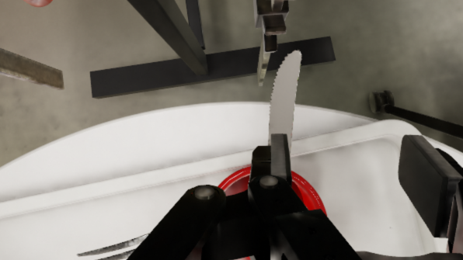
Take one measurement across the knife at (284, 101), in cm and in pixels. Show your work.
Actual span ~ 1.6 cm
Edges: (270, 100), (295, 103)
Span in pixels = sqrt((295 - 270)**2 + (103 - 100)**2) = 25 px
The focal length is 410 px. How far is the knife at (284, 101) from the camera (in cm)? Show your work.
Depth = focal length * actual span / span in pixels = 410 * 1.6 / 25 = 26.2 cm
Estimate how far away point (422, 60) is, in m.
1.137
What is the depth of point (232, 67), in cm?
101.9
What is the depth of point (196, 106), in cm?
38.7
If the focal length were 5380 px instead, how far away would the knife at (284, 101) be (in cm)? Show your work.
Depth = focal length * actual span / span in pixels = 5380 * 1.6 / 25 = 344.3 cm
